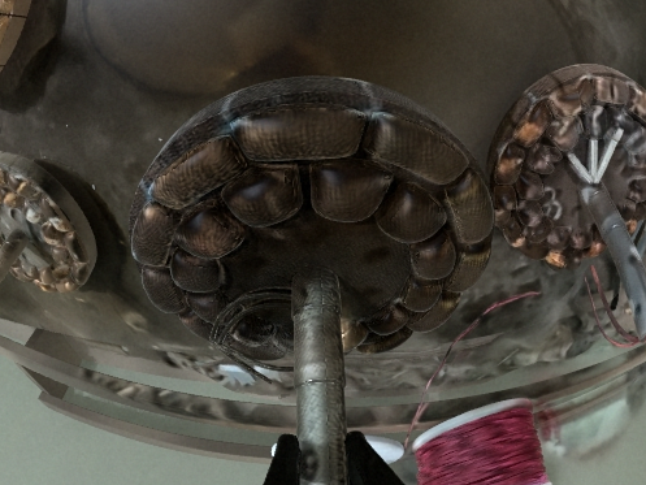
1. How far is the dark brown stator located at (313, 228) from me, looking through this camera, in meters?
0.097 m
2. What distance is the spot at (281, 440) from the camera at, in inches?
2.9 in
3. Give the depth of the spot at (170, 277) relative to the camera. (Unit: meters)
0.108 m
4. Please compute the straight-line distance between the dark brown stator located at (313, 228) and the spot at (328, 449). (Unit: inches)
2.6 in
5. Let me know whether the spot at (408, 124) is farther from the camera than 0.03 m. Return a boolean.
True
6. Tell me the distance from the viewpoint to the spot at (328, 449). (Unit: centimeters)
6.9 cm
